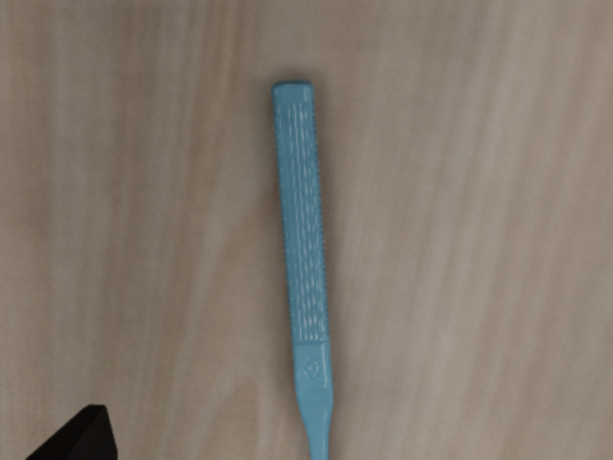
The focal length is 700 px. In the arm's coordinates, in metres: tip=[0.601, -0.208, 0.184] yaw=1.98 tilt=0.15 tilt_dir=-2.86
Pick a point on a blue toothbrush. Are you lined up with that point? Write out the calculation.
Blue toothbrush: pixel (291, 96)
Where the gripper would land: (350, 209)
Gap right in the picture: about -0.016 m
Gap up in the picture: about 0.036 m
Picture right, in the arm's axes = (cos(yaw), sin(yaw)) = (cos(1.98), sin(1.98)) = (-0.398, 0.917)
Picture up, in the arm's axes = (-sin(yaw), cos(yaw)) = (-0.917, -0.398)
Move = gap right * picture right + gap up * picture up = -0.016 * (-0.398, 0.917) + 0.036 * (-0.917, -0.398) = (-0.027, -0.029) m
Goal = tip + move = (0.601, -0.208) + (-0.027, -0.029) = (0.574, -0.237) m
Length of the move = sqrt((-0.027)^2 + (-0.029)^2) = 0.040 m
Lined up (within 0.02 m)? 0.040 >= 0.02, so no
